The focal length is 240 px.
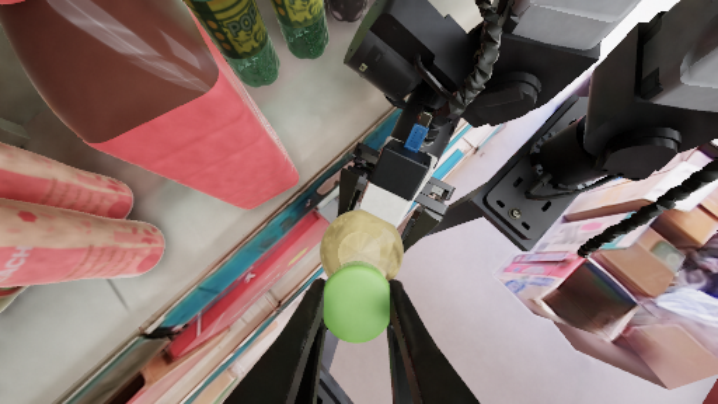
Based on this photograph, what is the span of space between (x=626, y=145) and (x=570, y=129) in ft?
0.25

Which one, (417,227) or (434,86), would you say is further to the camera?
(417,227)

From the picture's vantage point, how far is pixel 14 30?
0.314 ft

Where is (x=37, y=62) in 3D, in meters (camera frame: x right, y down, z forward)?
(-0.138, -0.060, 0.101)

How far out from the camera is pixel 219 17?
9.37 inches

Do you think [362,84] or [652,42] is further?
[362,84]

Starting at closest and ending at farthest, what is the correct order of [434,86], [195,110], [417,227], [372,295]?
[372,295]
[195,110]
[434,86]
[417,227]

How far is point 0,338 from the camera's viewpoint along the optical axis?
0.892 feet

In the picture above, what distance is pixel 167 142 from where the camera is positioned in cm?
14.7

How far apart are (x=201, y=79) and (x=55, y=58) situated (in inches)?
2.05

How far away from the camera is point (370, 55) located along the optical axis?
0.612ft

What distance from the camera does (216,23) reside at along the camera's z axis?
243 millimetres

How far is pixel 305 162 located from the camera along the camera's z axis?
317 mm

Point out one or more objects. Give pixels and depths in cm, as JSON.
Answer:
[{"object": "big red drink bottle", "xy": [219, 142], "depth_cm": 16.9}, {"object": "pink juice bottle", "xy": [53, 240], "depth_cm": 18.3}]

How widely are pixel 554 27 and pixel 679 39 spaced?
75mm

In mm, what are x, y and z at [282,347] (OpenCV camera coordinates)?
(-21, 39, 63)

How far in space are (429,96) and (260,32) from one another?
216 mm

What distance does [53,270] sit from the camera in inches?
7.41
